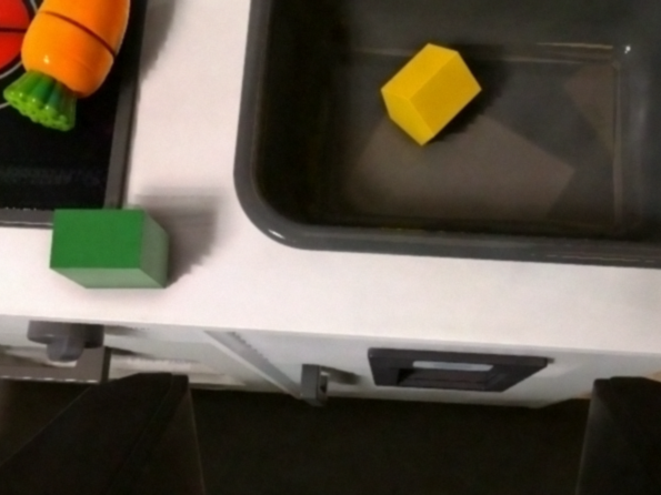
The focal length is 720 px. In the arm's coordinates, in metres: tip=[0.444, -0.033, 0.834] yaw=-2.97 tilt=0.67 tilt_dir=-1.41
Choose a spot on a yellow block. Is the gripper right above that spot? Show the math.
Yellow block: at (413, 91)
Going straight down, the gripper lands at: (386, 452)
Gap right in the image: about 0.015 m
Gap up in the image: about 0.187 m
Image right, in the arm's axes = (cos(yaw), sin(yaw)) = (cos(-2.97), sin(-2.97)) = (-0.985, -0.171)
Image up, in the arm's axes = (-sin(yaw), cos(yaw)) = (0.171, -0.985)
Move = gap right * image right + gap up * image up = 0.015 * (-0.985, -0.171) + 0.187 * (0.171, -0.985) = (0.017, -0.187) m
Goal = tip + move = (0.444, -0.033) + (0.017, -0.187) = (0.461, -0.220) m
Distance to move = sqrt(0.017^2 + (-0.187)^2) = 0.188 m
Lined up (within 0.02 m)? 0.188 >= 0.02, so no
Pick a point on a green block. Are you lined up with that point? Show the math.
Green block: at (128, 236)
Going straight down, the gripper lands at: (386, 452)
Gap right in the image: about -0.110 m
Gap up in the image: about 0.088 m
Image right, in the arm's axes = (cos(yaw), sin(yaw)) = (cos(-2.97), sin(-2.97)) = (-0.985, -0.171)
Image up, in the arm's axes = (-sin(yaw), cos(yaw)) = (0.171, -0.985)
Move = gap right * image right + gap up * image up = -0.110 * (-0.985, -0.171) + 0.088 * (0.171, -0.985) = (0.123, -0.068) m
Goal = tip + move = (0.444, -0.033) + (0.123, -0.068) = (0.567, -0.101) m
Distance to move = sqrt(0.123^2 + (-0.068)^2) = 0.141 m
Lined up (within 0.02 m)? 0.141 >= 0.02, so no
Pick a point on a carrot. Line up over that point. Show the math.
Carrot: at (63, 46)
Going straight down, the gripper lands at: (386, 452)
Gap right in the image: about -0.143 m
Gap up in the image: about 0.176 m
Image right, in the arm's axes = (cos(yaw), sin(yaw)) = (cos(-2.97), sin(-2.97)) = (-0.985, -0.171)
Image up, in the arm's axes = (-sin(yaw), cos(yaw)) = (0.171, -0.985)
Move = gap right * image right + gap up * image up = -0.143 * (-0.985, -0.171) + 0.176 * (0.171, -0.985) = (0.171, -0.149) m
Goal = tip + move = (0.444, -0.033) + (0.171, -0.149) = (0.615, -0.182) m
Distance to move = sqrt(0.171^2 + (-0.149)^2) = 0.227 m
Lined up already (within 0.02 m)? 0.227 >= 0.02, so no
